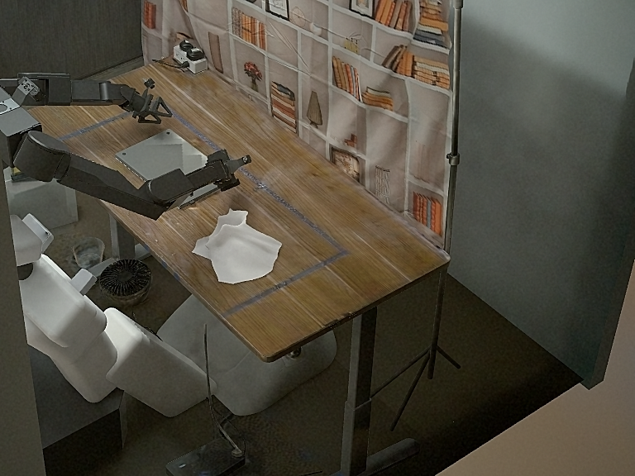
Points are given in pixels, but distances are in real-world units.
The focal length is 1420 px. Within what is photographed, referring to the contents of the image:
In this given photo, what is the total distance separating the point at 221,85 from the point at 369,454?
4.693ft

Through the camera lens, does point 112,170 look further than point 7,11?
No

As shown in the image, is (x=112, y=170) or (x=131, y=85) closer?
(x=112, y=170)

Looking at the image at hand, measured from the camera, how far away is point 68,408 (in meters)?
4.768

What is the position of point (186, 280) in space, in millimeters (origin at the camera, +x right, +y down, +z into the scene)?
(-403, 131, 4364)

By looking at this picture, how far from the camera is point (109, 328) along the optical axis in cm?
479.0

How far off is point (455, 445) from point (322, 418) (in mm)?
488

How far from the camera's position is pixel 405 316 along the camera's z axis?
553.1 centimetres

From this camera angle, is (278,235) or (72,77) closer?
(278,235)

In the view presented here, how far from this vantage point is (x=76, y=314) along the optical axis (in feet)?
13.895

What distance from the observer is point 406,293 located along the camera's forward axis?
563.2 cm

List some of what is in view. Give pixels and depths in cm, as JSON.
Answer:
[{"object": "white cloth", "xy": [234, 257], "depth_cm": 440.6}, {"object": "clear tub", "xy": [93, 255], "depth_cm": 573.7}, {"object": "floor fan", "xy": [118, 274], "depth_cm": 553.4}]

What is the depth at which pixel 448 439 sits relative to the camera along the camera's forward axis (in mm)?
5059

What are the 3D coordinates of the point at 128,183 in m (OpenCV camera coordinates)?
(-0.556, -0.159, 4.178)

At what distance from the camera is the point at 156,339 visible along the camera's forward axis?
497.5 centimetres

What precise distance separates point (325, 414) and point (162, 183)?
1.299m

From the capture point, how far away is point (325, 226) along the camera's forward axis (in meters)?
4.584

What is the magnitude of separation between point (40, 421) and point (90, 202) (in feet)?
4.885
